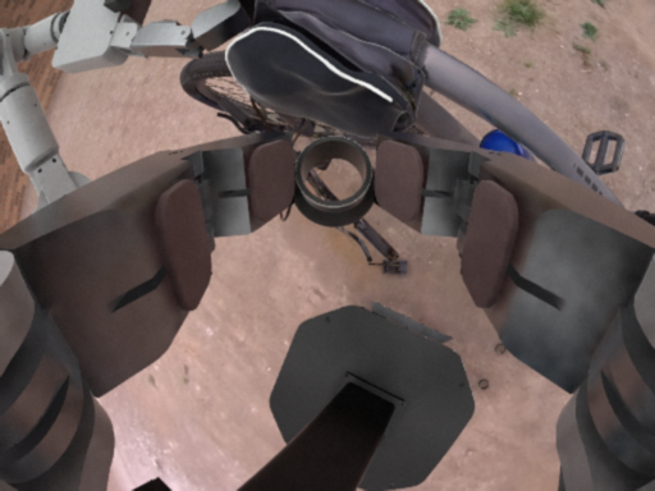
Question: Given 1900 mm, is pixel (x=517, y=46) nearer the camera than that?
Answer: yes

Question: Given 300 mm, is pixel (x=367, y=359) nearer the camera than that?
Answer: no

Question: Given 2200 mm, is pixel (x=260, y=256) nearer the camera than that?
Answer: yes

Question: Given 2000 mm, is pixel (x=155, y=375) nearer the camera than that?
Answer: yes

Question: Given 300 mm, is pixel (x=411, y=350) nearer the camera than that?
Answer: no

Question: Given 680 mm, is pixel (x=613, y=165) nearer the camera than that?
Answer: yes

